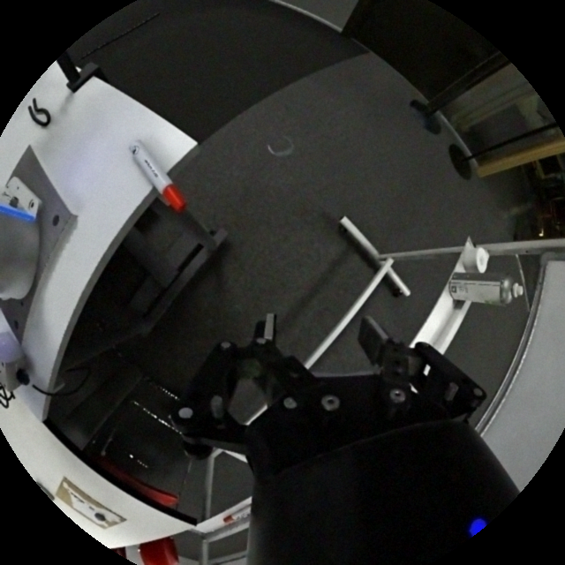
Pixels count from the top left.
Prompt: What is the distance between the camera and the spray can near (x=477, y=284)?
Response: 327 millimeters

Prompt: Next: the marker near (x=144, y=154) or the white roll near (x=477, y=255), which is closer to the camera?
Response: the marker

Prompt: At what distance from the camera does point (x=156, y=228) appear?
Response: 888 millimeters

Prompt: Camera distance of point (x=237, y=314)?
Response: 979 millimeters

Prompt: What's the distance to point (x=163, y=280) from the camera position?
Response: 780 millimeters

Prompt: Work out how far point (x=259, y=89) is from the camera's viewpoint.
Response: 925 millimeters

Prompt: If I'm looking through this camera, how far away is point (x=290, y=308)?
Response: 1020 millimeters

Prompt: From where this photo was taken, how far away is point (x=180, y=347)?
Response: 936 millimeters

